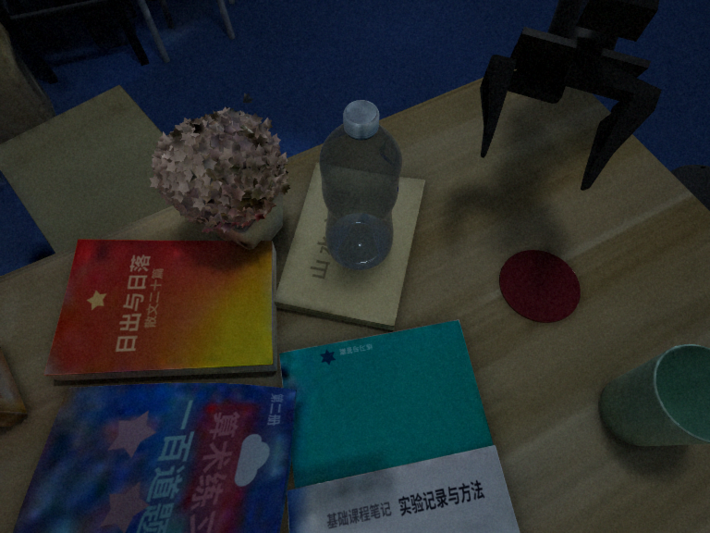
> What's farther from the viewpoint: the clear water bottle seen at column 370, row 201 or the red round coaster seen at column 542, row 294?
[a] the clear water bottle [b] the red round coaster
b
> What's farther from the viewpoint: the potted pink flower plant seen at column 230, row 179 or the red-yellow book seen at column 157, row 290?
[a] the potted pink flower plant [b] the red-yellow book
b
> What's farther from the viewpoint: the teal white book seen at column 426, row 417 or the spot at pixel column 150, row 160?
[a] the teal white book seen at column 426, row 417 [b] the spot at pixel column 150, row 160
b
